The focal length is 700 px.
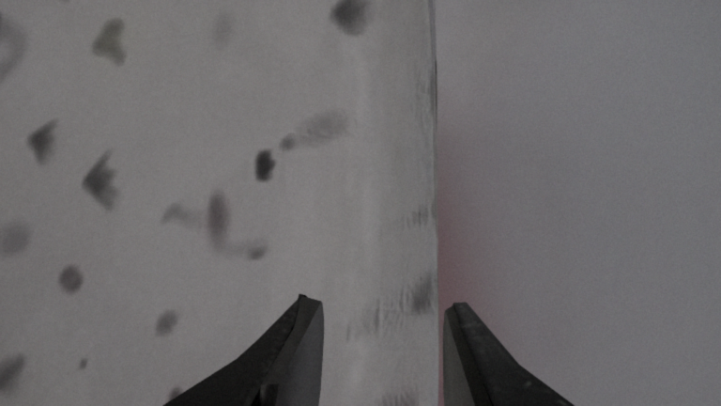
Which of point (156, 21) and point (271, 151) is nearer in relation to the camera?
point (271, 151)

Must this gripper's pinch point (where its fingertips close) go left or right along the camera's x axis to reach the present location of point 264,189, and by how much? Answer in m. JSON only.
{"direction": "left", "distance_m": 0.041}

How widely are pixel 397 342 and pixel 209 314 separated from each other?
2.71 inches

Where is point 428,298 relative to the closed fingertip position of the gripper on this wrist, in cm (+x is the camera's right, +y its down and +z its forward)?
(2.1, 1.6, 11.3)

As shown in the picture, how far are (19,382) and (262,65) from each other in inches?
6.01

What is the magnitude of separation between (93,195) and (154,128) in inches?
1.43

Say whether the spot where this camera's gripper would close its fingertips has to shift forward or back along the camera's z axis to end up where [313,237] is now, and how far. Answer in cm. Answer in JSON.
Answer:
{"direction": "forward", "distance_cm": 10.9}

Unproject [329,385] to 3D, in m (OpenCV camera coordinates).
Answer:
(-0.010, 0.060, 0.231)

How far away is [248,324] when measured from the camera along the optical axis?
249mm

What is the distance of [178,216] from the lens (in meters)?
0.272

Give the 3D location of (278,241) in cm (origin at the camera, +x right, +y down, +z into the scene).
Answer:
(-3.0, 1.4, 25.9)

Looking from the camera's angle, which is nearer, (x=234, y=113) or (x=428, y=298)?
(x=428, y=298)

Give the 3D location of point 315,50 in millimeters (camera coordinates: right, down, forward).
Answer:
(-18, -60, 278)

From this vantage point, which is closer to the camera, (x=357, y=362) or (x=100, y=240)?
(x=357, y=362)

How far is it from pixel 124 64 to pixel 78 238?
7.6 cm

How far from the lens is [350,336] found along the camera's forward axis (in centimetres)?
23.5

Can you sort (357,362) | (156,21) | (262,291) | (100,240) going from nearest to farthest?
1. (357,362)
2. (262,291)
3. (100,240)
4. (156,21)

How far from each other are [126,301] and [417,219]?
0.372 ft

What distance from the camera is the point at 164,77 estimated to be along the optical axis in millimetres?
291

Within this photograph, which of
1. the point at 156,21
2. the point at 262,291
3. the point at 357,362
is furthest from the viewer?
the point at 156,21

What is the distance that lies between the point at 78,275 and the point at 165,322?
0.145 feet

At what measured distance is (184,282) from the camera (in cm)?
26.2

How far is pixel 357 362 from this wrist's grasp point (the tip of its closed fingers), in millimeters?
93

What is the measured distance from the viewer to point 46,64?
12.06 inches

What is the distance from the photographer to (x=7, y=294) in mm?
277

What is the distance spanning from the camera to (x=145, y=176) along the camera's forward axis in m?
0.280

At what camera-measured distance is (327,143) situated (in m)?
0.265
